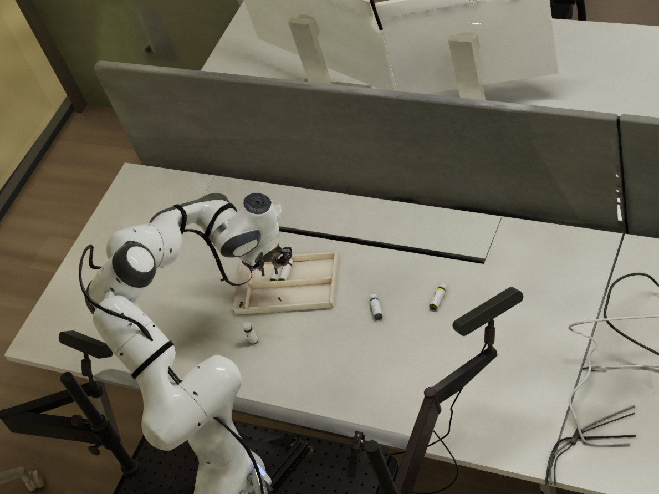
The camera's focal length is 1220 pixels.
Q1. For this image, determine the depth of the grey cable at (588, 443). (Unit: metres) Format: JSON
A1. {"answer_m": 2.91}

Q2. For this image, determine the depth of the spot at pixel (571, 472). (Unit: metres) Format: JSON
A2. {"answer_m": 2.88}

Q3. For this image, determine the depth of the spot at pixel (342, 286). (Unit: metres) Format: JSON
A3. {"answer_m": 3.41}

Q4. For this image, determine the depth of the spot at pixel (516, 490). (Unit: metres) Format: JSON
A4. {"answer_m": 3.68}

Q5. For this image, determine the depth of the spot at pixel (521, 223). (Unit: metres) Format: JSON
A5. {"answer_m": 3.40}

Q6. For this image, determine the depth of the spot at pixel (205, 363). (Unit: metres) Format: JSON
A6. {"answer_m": 2.74}

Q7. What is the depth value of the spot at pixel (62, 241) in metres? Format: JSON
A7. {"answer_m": 4.84}

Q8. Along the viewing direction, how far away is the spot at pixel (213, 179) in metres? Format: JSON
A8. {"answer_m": 3.80}

